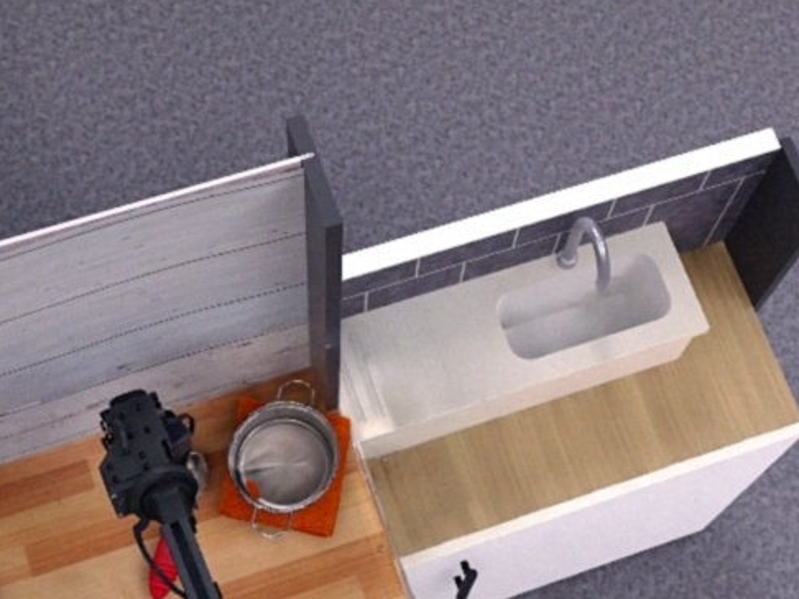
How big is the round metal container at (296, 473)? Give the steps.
Physical size: about 10.3 cm
Opposite edges: (244, 498), (324, 418)
Size in the image = sqrt((324 - 244)^2 + (498 - 418)^2) = 113 px
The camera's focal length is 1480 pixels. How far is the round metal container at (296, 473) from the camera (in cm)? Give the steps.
Distance = focal length * physical size / size in the image = 1480 * 10.3 / 113 = 134.9 cm
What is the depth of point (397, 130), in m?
2.159
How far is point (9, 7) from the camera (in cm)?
217.0
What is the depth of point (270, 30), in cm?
219.4
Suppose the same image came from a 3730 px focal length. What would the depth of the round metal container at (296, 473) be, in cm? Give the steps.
Distance = focal length * physical size / size in the image = 3730 * 10.3 / 113 = 340.0 cm
